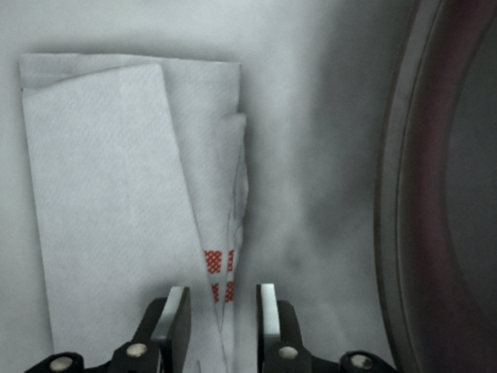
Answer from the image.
how to center the jaws on the spot at (x=287, y=126)? left or right, up or down, how much
[centimeters] Leave out the unit. Use signs: + is right and up. (3, 7)
Is the spot at (x=299, y=224) on the gripper's right or left side? right
To point the jaws dead-on at the spot at (x=0, y=202), how much should they move horizontally and vertically in the tool frame (centimeters)? Leave out the unit. Positive means right and up. (-9, 4)
